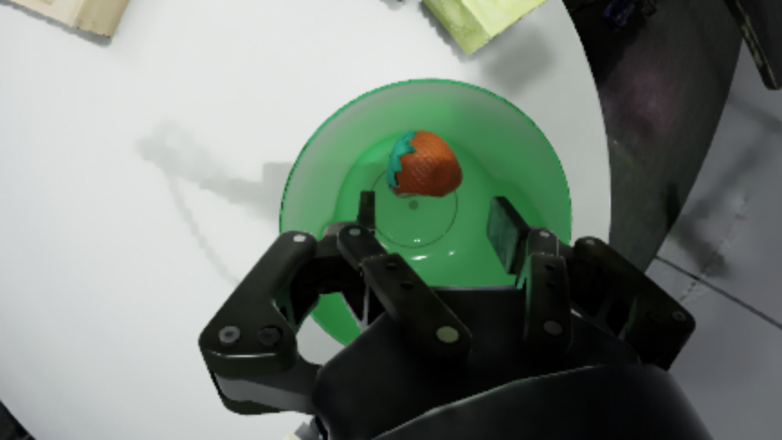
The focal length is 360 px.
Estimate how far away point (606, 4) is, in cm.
89.0
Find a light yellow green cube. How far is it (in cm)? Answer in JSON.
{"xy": [485, 0], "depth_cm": 17.6}
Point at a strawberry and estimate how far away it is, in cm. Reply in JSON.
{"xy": [422, 172], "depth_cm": 20.1}
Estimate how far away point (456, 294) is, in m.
0.10
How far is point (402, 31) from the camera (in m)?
0.23
